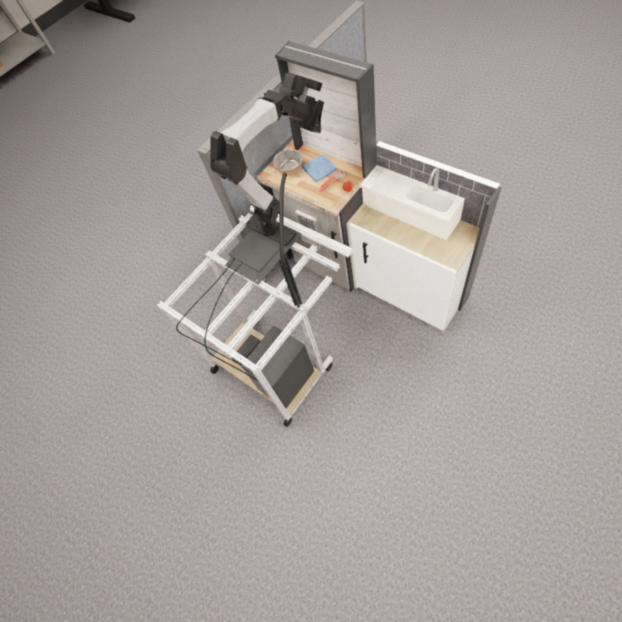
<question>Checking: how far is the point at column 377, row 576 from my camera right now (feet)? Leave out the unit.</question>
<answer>5.2</answer>
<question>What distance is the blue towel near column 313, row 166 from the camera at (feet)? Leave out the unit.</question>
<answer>5.9</answer>
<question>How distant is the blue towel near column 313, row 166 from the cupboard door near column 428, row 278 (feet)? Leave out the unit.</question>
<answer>2.1</answer>
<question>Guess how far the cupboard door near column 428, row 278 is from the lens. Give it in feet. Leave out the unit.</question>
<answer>5.7</answer>
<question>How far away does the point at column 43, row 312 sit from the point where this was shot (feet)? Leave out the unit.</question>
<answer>8.0</answer>
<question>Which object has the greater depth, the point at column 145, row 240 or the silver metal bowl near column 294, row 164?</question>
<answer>point at column 145, row 240</answer>
